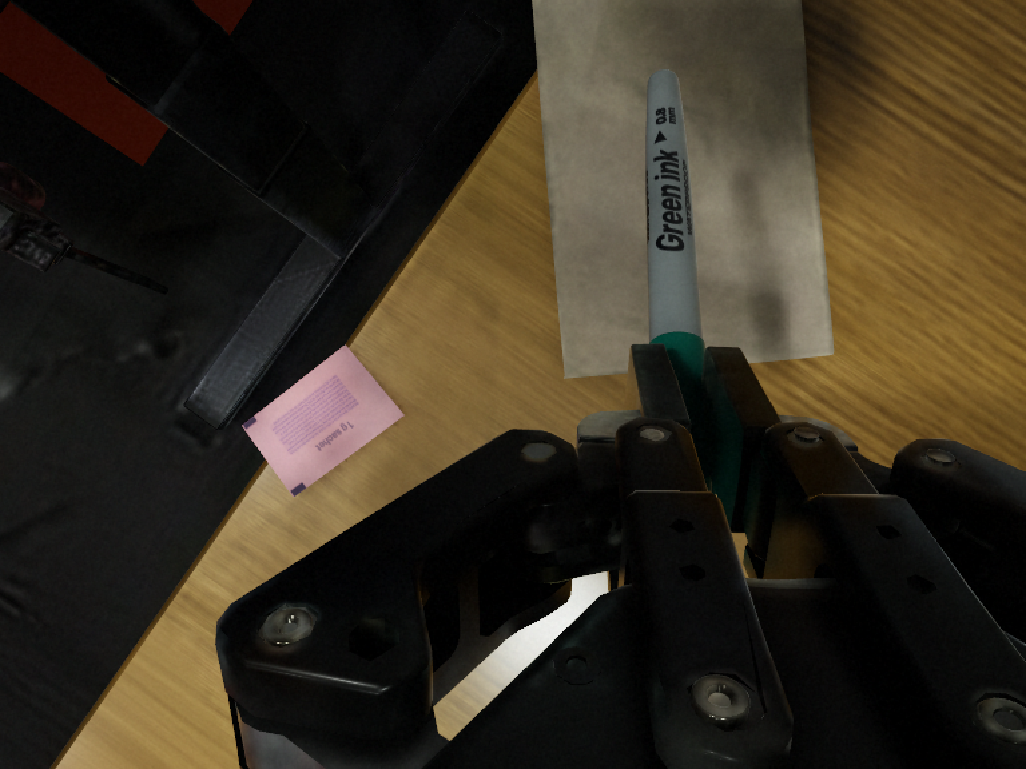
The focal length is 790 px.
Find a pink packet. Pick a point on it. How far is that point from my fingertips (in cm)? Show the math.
Where the fingertips would meet: pixel (680, 384), depth ~ 16.9 cm
Pink packet: pixel (326, 398), depth ~ 31.0 cm
Forward = object depth - fingertip depth = 31.0 - 16.9 = 14.1 cm
Right of the fingertips ~ -10.8 cm
Down from the fingertips ~ 0.5 cm
Distance = sqrt(forward**2 + right**2 + down**2) = sqrt(14.1**2 + (-10.8)**2 + 0.5**2) = 17.8 cm
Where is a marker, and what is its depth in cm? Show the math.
Location: (681, 287)
Opposite edges: (646, 206), (691, 203)
Apparent size = sqrt((691 - 646)**2 + (206 - 203)**2) = 45 px
Actual size ~ 1.1 cm
Distance = focal length * actual size / apparent size = 790 * 1.1 / 45 = 19.3 cm
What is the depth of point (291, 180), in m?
0.754
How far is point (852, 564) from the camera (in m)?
0.091
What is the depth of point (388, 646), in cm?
8.6
